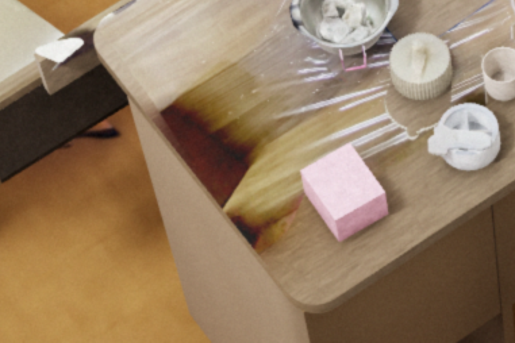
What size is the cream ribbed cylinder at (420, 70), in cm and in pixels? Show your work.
True span ≈ 9.1 cm
Edge pixels: (417, 32), (423, 99)
Span in pixels = √((423 − 417)² + (99 − 32)²) = 67 px
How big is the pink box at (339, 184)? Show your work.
True span ≈ 10.9 cm
Edge pixels: (322, 158), (367, 226)
Span in pixels = √((367 − 322)² + (226 − 158)²) = 82 px
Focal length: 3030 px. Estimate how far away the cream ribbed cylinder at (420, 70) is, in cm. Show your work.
Depth = focal length × true span ÷ span in pixels = 3030 × 9.1 ÷ 67 = 411.5 cm
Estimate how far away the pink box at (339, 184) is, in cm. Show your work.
Depth = focal length × true span ÷ span in pixels = 3030 × 10.9 ÷ 82 = 402.8 cm
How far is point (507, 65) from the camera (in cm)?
408.7
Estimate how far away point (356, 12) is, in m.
4.153
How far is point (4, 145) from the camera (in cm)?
427.8
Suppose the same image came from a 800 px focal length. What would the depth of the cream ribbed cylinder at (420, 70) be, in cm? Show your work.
Depth = focal length × true span ÷ span in pixels = 800 × 9.1 ÷ 67 = 108.7 cm
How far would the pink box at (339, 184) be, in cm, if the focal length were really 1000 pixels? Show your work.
Depth = focal length × true span ÷ span in pixels = 1000 × 10.9 ÷ 82 = 132.9 cm
